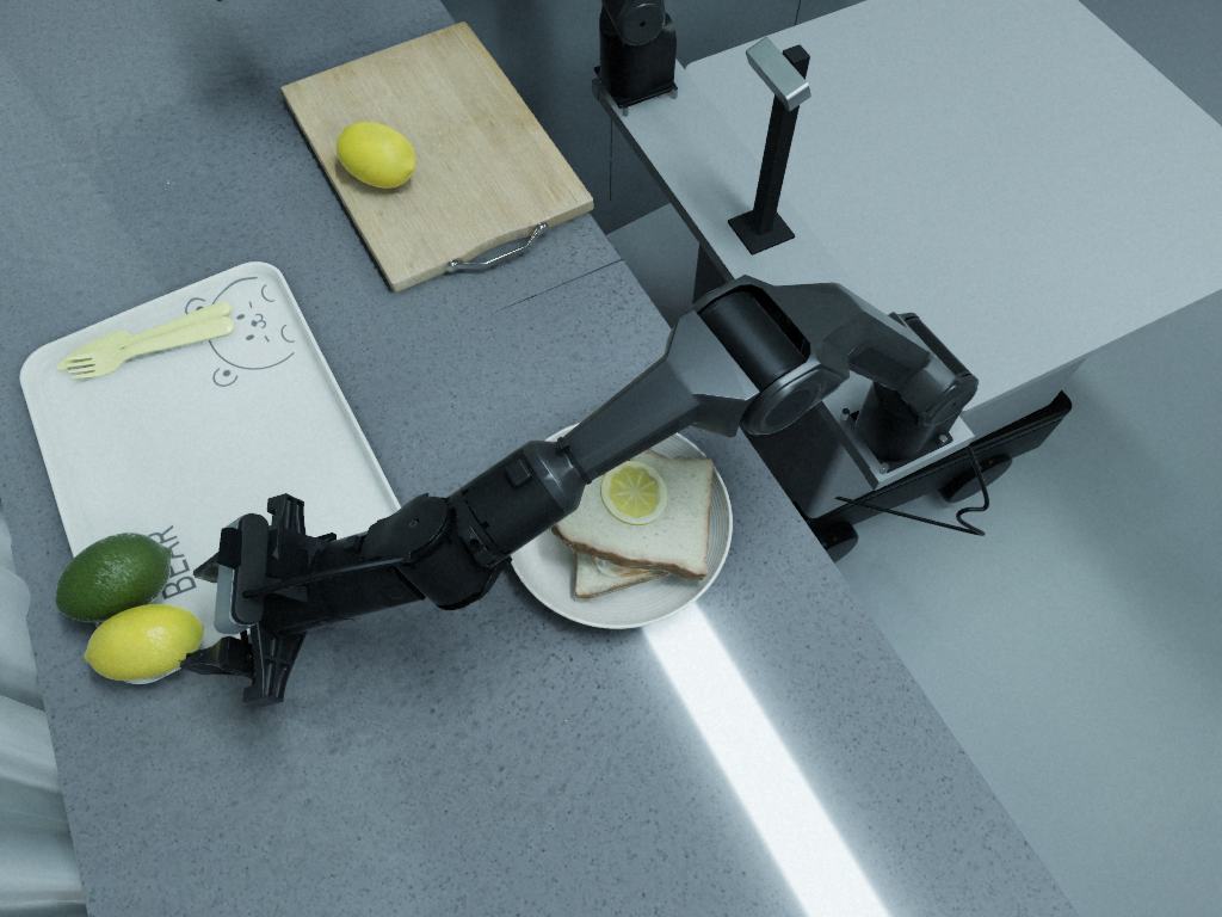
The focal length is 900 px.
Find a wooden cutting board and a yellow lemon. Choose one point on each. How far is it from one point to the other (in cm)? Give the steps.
Wooden cutting board: at (444, 208), depth ≈ 94.7 cm
Yellow lemon: at (174, 627), depth ≈ 70.4 cm
Difference across the image ≈ 42.8 cm
Depth difference = 94.7 - 70.4 = 24.3 cm
Straight-line distance = √(difference across the image² + depth difference²) = √(42.8² + 24.3²) = 49.2 cm
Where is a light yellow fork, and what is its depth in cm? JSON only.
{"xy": [111, 362], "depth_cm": 86.8}
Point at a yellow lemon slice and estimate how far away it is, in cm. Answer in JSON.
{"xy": [634, 492], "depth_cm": 74.8}
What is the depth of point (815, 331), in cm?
61.0
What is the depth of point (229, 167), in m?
0.995
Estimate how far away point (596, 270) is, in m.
0.934
